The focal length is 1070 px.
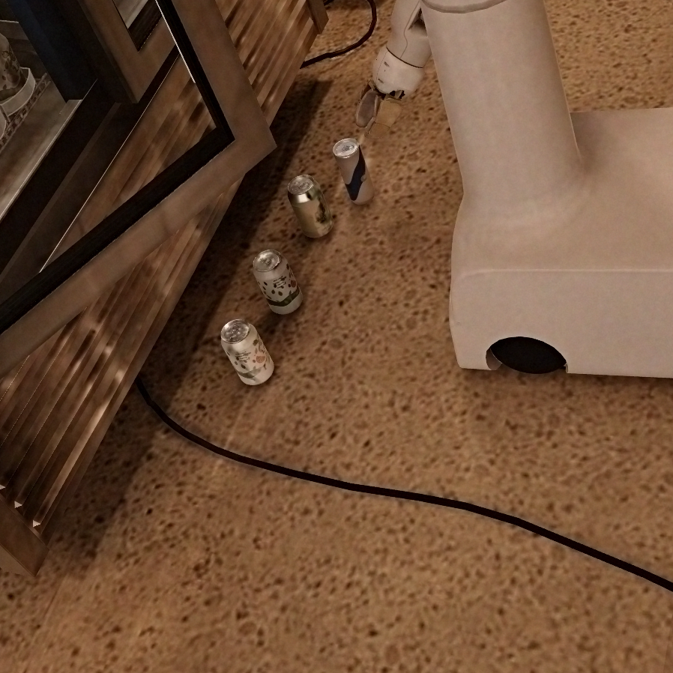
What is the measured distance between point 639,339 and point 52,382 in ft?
2.912

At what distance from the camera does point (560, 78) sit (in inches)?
58.63

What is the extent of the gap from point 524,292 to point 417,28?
576mm

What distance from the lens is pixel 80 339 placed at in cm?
168.4

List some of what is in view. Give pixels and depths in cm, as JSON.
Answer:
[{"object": "green can", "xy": [300, 200], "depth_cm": 204.8}, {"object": "white soda can", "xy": [240, 331], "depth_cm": 185.6}, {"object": "slim drink can", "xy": [357, 186], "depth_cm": 211.6}]

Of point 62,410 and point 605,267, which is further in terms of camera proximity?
point 62,410

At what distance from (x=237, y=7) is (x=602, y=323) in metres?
0.939

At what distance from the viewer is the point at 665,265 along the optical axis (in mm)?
1480

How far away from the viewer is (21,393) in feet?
5.151

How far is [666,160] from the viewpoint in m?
1.605

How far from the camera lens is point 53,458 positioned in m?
1.642

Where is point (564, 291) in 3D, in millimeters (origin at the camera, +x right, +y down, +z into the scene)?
(334, -66, 1564)

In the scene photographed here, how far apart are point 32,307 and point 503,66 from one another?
0.698 metres

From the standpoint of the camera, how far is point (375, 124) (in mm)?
1955

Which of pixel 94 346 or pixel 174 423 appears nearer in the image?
pixel 94 346

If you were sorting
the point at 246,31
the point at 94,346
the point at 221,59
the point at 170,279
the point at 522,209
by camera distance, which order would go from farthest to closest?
the point at 246,31
the point at 170,279
the point at 94,346
the point at 522,209
the point at 221,59

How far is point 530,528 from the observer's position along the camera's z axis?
158.4 centimetres

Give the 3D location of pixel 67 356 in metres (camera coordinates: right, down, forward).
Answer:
(-0.416, 0.031, 1.659)
